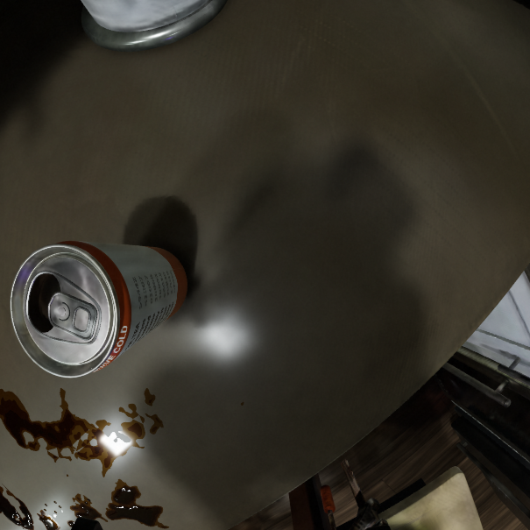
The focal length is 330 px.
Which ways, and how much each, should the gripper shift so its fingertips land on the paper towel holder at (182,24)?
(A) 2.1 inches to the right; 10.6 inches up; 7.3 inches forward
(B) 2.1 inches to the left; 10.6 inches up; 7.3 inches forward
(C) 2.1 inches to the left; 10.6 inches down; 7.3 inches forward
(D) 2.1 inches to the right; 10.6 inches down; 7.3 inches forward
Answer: B
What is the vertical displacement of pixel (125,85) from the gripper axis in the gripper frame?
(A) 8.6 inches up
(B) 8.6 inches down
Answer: A
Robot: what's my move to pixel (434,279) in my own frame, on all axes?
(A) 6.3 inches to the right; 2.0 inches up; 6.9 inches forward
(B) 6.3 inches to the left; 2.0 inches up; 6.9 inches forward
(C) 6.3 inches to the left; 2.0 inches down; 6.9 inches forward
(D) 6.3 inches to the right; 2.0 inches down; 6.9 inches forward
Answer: A
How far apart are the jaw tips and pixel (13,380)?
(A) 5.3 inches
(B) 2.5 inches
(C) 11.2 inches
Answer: C
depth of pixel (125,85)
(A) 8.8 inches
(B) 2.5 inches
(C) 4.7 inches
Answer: A
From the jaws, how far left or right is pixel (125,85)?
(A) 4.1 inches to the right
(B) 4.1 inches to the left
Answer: B
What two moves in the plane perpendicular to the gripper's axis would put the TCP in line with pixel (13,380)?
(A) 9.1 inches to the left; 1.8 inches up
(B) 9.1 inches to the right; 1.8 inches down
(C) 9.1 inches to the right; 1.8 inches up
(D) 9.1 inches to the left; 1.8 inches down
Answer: D
